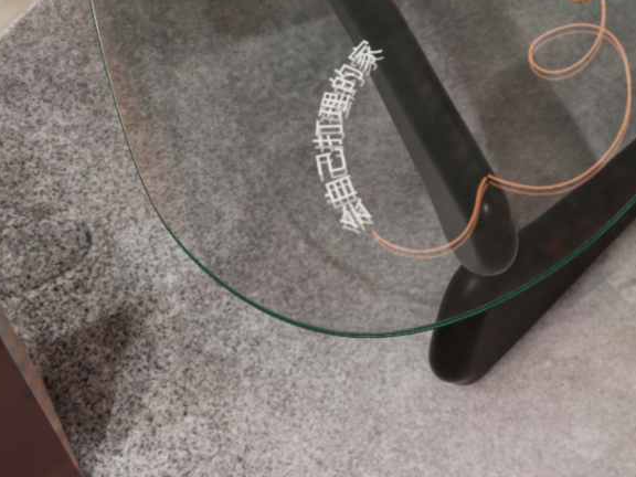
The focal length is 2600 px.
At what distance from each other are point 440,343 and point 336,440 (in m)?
0.161

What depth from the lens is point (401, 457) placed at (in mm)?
2615

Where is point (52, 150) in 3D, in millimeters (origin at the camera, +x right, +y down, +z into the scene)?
(-291, -96, 2846)

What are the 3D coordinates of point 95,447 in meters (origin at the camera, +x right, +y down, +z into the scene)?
(-0.228, 0.214, 2.668)

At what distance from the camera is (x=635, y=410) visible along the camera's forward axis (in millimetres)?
2603

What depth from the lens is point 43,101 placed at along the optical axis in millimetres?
2879

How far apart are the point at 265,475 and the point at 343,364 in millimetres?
143

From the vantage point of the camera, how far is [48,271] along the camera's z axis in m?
2.775

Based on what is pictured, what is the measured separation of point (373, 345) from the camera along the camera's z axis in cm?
267.9

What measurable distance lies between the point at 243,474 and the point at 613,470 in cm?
37.2

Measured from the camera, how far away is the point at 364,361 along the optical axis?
2671mm

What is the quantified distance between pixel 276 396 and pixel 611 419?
1.125ft

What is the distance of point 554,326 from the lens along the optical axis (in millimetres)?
2660

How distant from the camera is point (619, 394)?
2.614m

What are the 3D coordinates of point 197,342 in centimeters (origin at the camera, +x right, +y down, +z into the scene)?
(-12.6, 10.9, 270.9)

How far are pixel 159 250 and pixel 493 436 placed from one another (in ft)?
1.384

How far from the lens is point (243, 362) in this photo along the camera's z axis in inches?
105.91
